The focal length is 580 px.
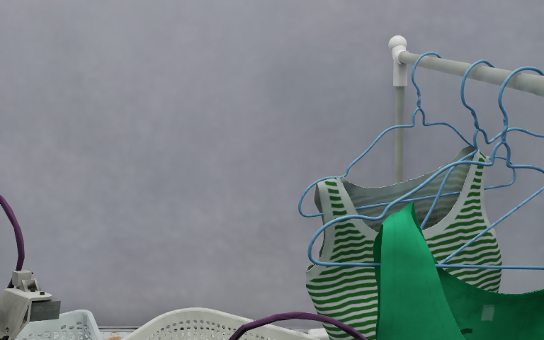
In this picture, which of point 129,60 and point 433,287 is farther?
point 129,60

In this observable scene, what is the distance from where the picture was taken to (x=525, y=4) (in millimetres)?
1017

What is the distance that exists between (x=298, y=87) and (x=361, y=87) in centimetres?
11.7

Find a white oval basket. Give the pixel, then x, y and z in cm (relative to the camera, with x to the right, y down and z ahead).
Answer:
(200, 314), at (-13.5, 27.4, 110.4)

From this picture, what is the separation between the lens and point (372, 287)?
822mm

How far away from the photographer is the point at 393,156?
1109 millimetres

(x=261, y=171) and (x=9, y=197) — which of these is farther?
(x=9, y=197)

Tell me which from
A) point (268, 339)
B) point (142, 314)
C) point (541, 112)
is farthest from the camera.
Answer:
point (142, 314)

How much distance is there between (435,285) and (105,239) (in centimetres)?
82.7

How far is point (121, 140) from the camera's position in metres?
1.162

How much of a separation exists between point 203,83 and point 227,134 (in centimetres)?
10.6

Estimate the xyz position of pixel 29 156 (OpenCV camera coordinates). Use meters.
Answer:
(-0.496, -0.027, 1.193)

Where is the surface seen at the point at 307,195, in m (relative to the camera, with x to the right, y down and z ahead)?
(0.069, 0.051, 1.147)

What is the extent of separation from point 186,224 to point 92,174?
21.7 cm

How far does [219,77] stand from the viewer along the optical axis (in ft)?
3.637

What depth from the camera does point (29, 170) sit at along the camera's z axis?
1200 mm

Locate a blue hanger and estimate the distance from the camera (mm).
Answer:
(380, 217), 574 mm

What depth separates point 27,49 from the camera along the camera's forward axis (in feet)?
3.730

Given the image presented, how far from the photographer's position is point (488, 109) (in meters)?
1.068
